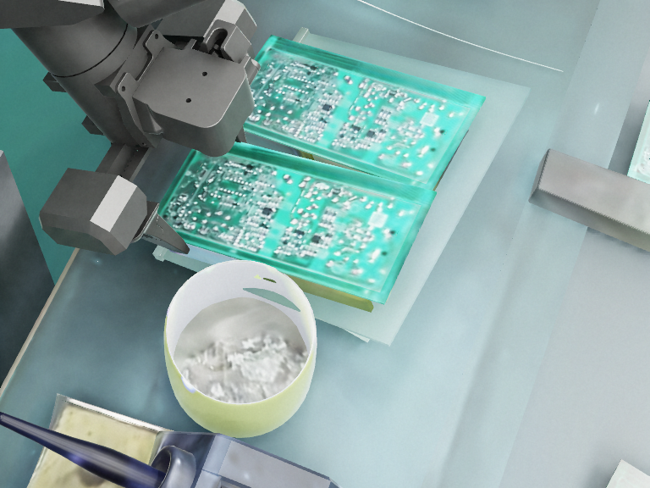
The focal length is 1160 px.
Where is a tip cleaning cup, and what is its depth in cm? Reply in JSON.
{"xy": [245, 377], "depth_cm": 77.8}
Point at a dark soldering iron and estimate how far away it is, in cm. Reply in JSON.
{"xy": [140, 476], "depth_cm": 68.8}
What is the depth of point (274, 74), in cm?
84.4
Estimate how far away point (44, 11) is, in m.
0.594
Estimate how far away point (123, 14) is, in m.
0.629
